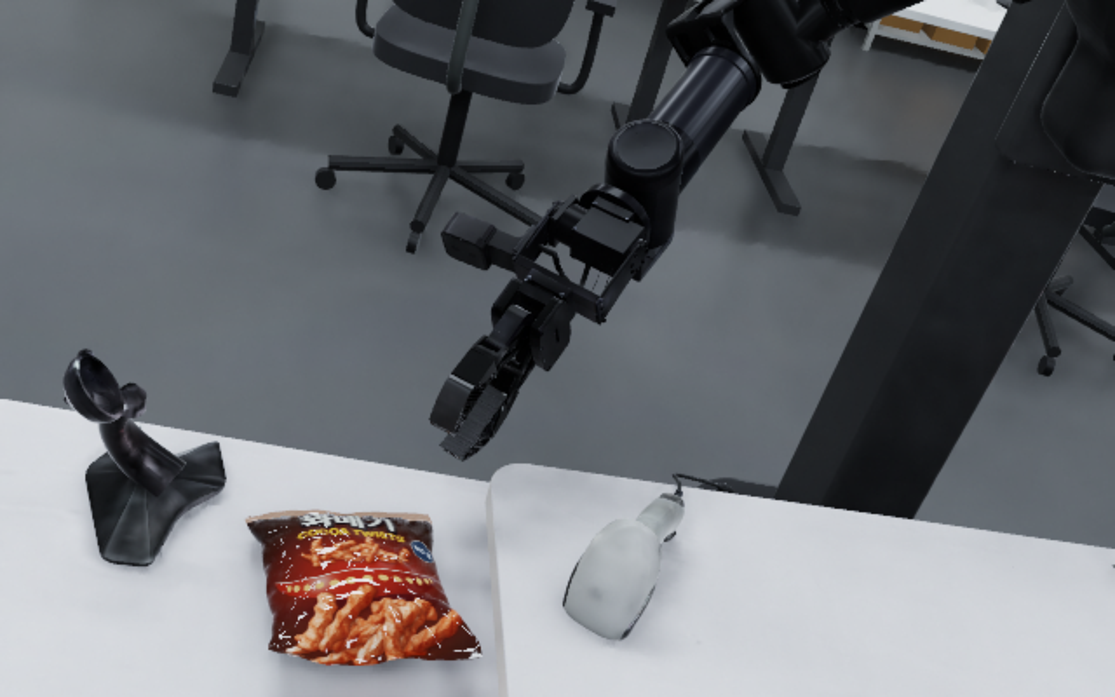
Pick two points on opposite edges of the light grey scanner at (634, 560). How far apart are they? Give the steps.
Real size ~ 6.2 cm
Edge pixels: (592, 539), (658, 572)
Apparent size = sqrt((658 - 592)**2 + (572 - 539)**2) = 74 px
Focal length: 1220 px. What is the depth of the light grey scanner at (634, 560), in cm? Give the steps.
Depth = focal length * real size / apparent size = 1220 * 6.2 / 74 = 102.2 cm
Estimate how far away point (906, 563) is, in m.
1.23
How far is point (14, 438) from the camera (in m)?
1.11
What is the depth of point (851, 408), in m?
1.75
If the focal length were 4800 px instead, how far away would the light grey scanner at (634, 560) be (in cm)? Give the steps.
Depth = focal length * real size / apparent size = 4800 * 6.2 / 74 = 402.2 cm
